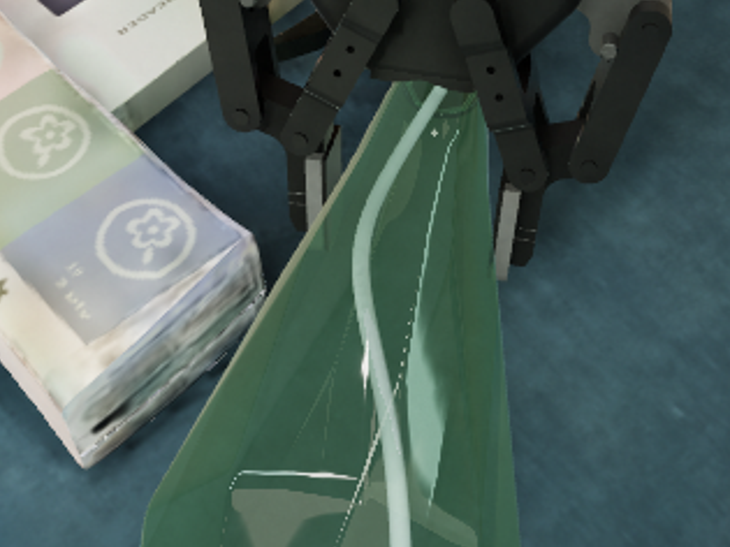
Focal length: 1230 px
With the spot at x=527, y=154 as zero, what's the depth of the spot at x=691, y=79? From the viewpoint, the spot at x=691, y=79 is farther than the spot at x=527, y=154 by approximately 10.9 cm.
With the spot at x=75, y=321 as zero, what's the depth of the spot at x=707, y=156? From the viewpoint, the spot at x=707, y=156 is farther than the spot at x=75, y=321 by approximately 8.3 cm.
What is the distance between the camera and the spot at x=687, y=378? The spot at x=687, y=378 sits 40.5 cm from the camera.
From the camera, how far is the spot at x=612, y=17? Measured from the camera, the spot at x=612, y=17 is 33.8 cm away.
